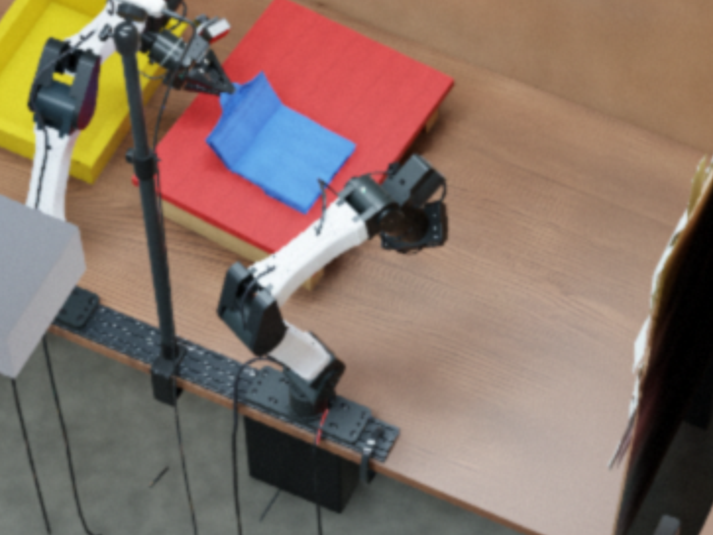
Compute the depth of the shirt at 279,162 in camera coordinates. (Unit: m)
About 4.43 m
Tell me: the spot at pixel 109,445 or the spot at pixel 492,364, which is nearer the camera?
The spot at pixel 492,364
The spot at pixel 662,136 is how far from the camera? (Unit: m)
About 4.60 m
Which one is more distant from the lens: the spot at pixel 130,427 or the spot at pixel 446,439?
The spot at pixel 130,427
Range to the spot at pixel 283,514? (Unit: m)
About 5.03 m
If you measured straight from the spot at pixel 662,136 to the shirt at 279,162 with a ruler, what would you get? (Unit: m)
About 0.69 m
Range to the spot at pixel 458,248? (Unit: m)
About 4.48 m
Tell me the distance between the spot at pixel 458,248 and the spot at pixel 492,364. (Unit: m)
About 0.24 m
